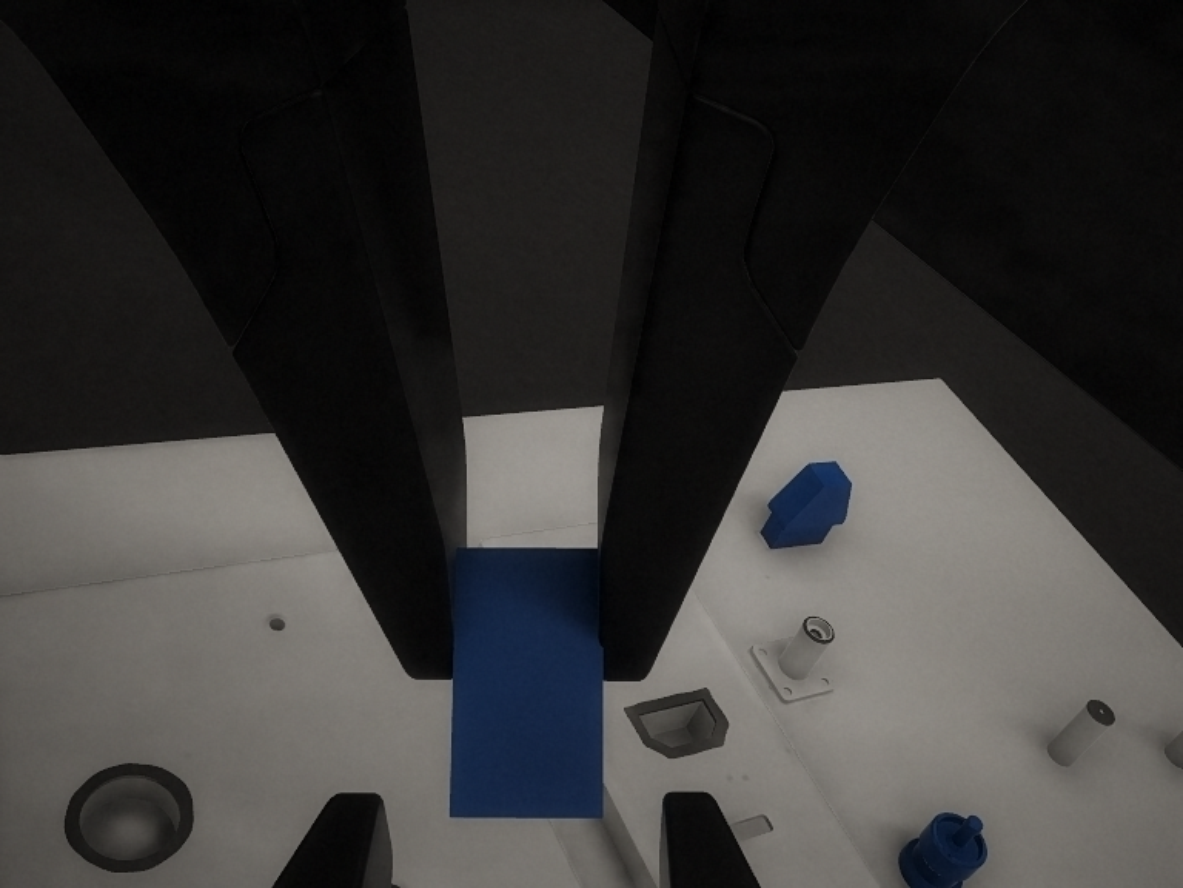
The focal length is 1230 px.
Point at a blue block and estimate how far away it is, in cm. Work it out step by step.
Pixel: (513, 635)
Opposite edges: (526, 547), (526, 818)
Span in the image = 818 - 547 = 271 px
Actual span: about 2.1 cm
Distance from the camera = focal length * actual span / span in the image = 1230 * 2.1 / 271 = 9.5 cm
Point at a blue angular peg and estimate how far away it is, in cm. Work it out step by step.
Pixel: (814, 486)
Opposite edges: (768, 546), (845, 474)
Span in the image = sqrt((845 - 768)^2 + (546 - 474)^2) = 105 px
Actual span: about 3.0 cm
Distance from the camera = focal length * actual span / span in the image = 1230 * 3.0 / 105 = 35.1 cm
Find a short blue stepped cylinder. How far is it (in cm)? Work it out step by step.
Pixel: (948, 836)
Opposite edges: (901, 850), (987, 850)
Span in the image = 987 - 901 = 86 px
Actual span: about 1.9 cm
Distance from the camera = focal length * actual span / span in the image = 1230 * 1.9 / 86 = 27.2 cm
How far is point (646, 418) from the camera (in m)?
0.086
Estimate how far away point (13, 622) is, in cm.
24.4
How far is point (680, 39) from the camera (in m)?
0.081
